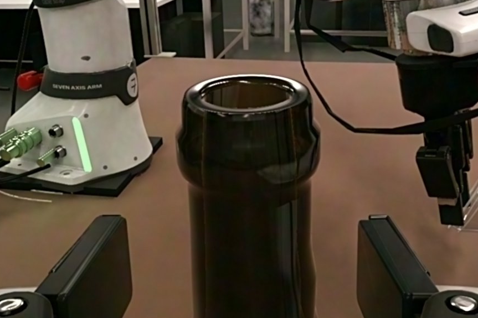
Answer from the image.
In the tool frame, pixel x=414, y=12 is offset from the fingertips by 0.14 m right, 0.07 m up and 0.32 m forward.
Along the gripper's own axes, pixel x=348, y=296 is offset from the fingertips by 0.08 m right, 0.19 m down and 0.32 m forward.
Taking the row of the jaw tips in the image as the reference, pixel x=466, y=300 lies below it.
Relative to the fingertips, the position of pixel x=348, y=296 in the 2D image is lower.
